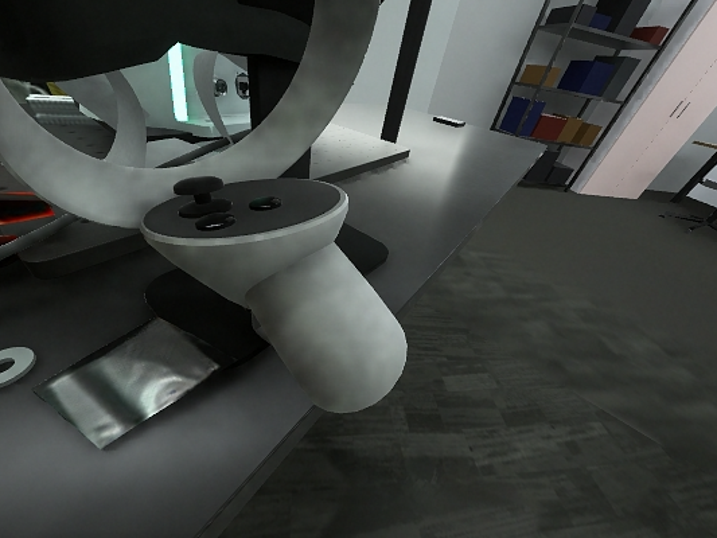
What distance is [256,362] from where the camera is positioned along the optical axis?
0.128 m

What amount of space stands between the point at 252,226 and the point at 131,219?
0.042 m

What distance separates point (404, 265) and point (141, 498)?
7.32 inches

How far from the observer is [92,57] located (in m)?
0.081

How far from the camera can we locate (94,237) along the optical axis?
157 mm

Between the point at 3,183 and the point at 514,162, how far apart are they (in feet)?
2.441

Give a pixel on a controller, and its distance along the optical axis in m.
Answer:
(249, 236), 0.065 m

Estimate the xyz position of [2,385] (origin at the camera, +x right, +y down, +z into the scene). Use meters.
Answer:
(-0.140, 0.046, 0.099)

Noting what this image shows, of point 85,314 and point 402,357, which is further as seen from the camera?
point 85,314

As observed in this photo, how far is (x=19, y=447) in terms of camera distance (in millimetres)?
87

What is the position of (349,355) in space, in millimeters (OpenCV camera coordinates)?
(-3, 22, 69)

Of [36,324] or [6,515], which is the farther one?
[36,324]

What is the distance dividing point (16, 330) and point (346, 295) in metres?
0.162

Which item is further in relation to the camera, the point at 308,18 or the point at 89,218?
the point at 308,18

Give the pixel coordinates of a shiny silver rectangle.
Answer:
[117, 378]

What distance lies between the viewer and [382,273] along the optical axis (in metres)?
0.202

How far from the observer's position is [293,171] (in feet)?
0.522

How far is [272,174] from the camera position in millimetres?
121

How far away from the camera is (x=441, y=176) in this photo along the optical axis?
0.423m

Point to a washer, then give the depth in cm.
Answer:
(24,362), 10.5 cm
